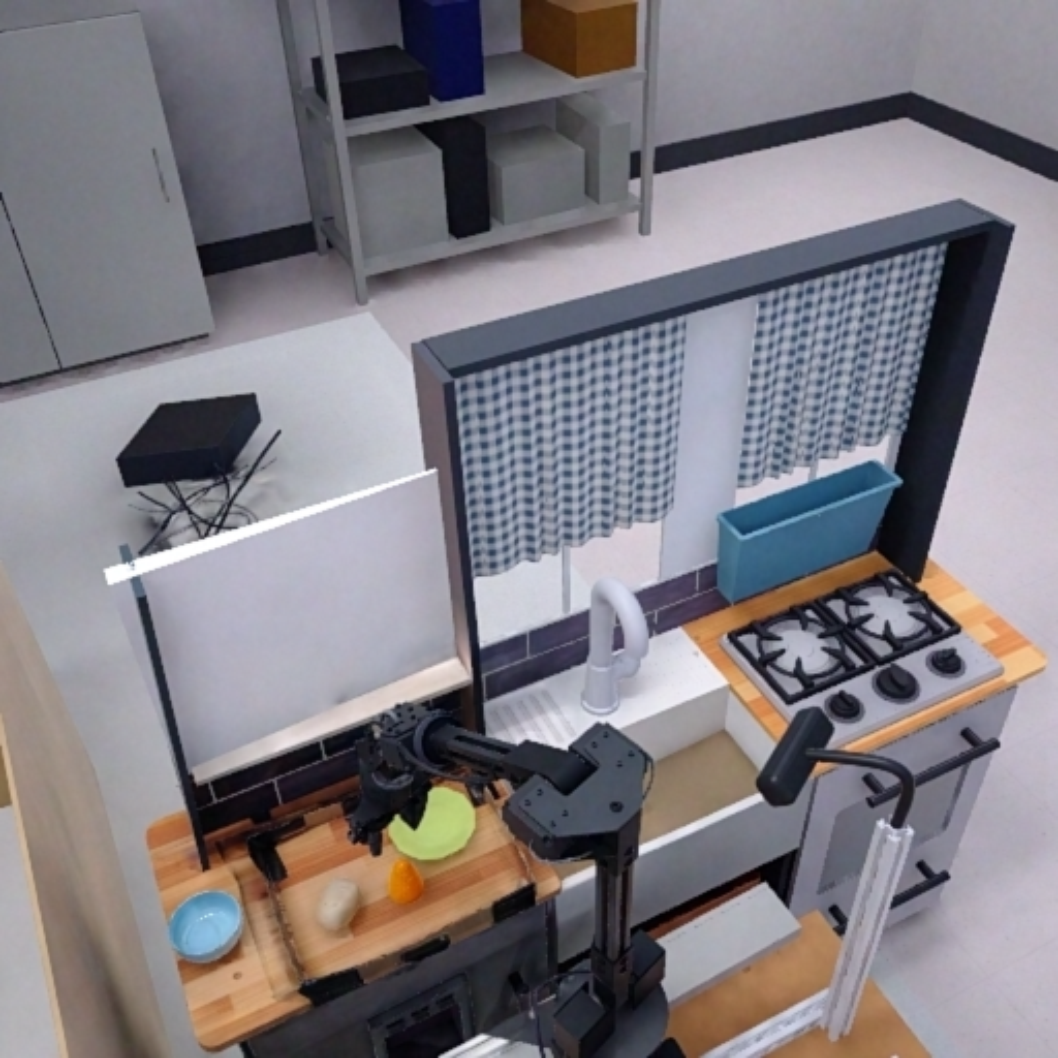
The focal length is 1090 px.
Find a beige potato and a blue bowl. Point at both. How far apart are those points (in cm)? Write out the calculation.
Beige potato: pixel (337, 906), depth ≈ 111.1 cm
Blue bowl: pixel (193, 930), depth ≈ 113.1 cm
Offset across the image ≈ 15.7 cm
Depth offset = 113.1 - 111.1 = 2.0 cm
Total distance = sqrt(offset across the image^2 + depth offset^2) = sqrt(15.7^2 + 2.0^2) = 15.8 cm
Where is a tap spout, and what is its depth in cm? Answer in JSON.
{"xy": [635, 625], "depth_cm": 117.5}
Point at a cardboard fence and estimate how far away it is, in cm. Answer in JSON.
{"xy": [337, 986], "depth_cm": 107.6}
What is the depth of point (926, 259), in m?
1.253
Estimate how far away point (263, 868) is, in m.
1.178
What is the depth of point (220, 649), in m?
1.062
